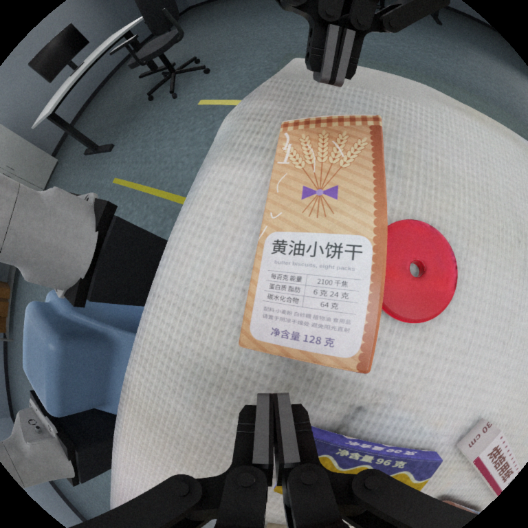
In the plane normal to the approach direction, the tool must move to align with the orange cookie box at (303, 302) by 21 mm to the right and 28 mm up.
In the plane normal to the approach direction, the tool must move to align with the surface at (309, 224) by 27 mm to the right and 76 mm up.
Right now, the surface at (127, 389) is 249 mm from the gripper tips.
